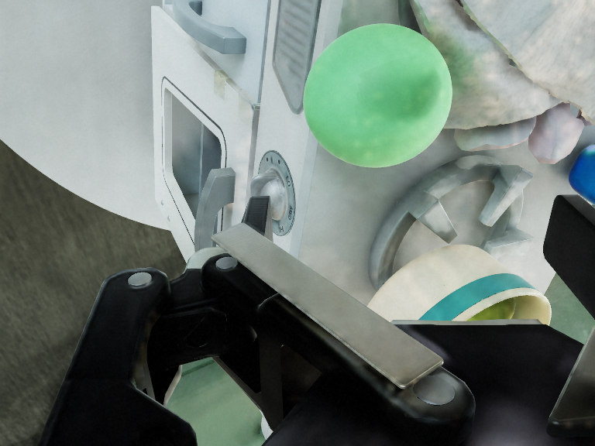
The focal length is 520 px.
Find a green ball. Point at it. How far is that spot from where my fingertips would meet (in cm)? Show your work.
Where the fingertips would meet: pixel (402, 203), depth ≈ 17.4 cm
Green ball: pixel (349, 91), depth ≈ 21.7 cm
Forward = object depth - fingertip depth = 21.7 - 17.4 = 4.3 cm
Right of the fingertips ≈ -1.3 cm
Down from the fingertips ≈ -4.8 cm
Straight-line distance = √(forward² + right² + down²) = √(4.3² + (-1.3)² + (-4.8)²) = 6.6 cm
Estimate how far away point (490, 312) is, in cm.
35.5
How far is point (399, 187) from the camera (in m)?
0.337
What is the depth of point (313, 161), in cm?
29.4
